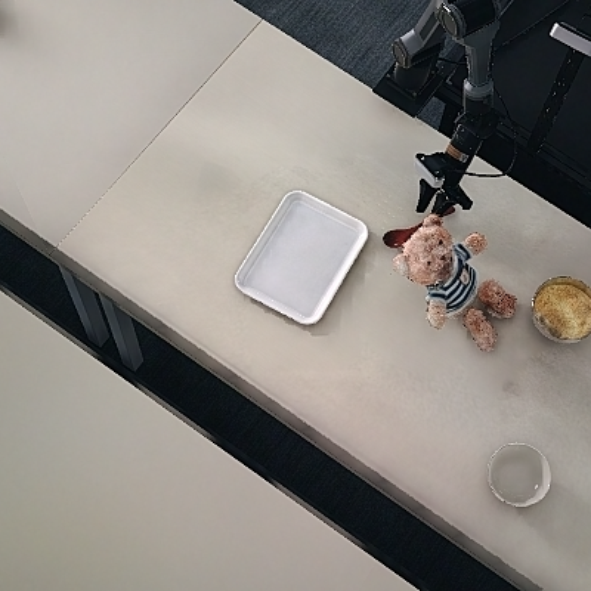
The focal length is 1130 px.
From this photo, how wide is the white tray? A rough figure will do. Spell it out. Nineteen centimetres
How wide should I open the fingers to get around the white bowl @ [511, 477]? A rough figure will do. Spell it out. Twelve centimetres
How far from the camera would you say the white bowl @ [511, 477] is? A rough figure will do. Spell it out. Two hundred eighteen centimetres
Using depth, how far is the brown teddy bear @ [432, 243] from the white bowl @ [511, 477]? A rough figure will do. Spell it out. Forty-eight centimetres
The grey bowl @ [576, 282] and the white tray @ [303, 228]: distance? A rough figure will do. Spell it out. Fifty-seven centimetres
